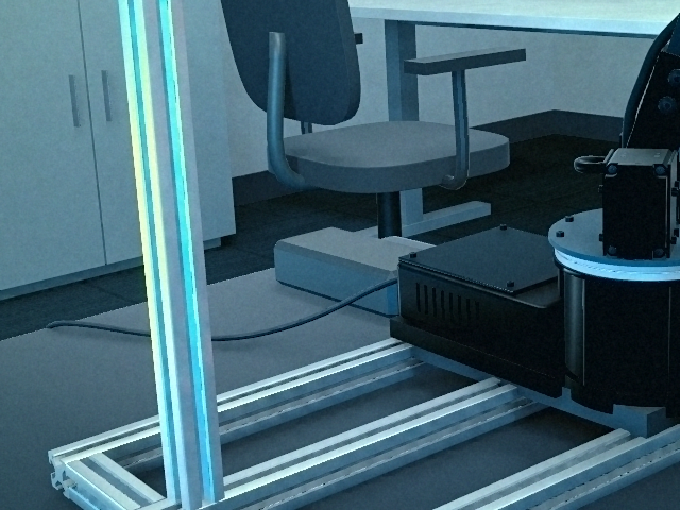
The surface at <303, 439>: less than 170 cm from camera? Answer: Yes
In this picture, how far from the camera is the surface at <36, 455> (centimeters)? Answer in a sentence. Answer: As far as I can tell, the surface at <36, 455> is 72.4 cm from the camera.
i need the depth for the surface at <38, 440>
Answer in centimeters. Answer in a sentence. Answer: The distance from the camera to the surface at <38, 440> is 74.4 cm.
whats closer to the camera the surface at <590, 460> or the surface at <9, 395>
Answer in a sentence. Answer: In the comparison between the surface at <590, 460> and the surface at <9, 395>, the closer to the camera is the surface at <590, 460>.
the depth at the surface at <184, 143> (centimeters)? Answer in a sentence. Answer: The camera sees the surface at <184, 143> at a depth of 56.4 cm.
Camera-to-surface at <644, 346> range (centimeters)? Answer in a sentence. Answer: Seen from the camera, the surface at <644, 346> lies at a depth of 65.2 cm.
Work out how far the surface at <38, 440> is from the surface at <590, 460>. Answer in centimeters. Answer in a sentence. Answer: The surface at <590, 460> lies at a distance from the surface at <38, 440> of about 31.0 cm.
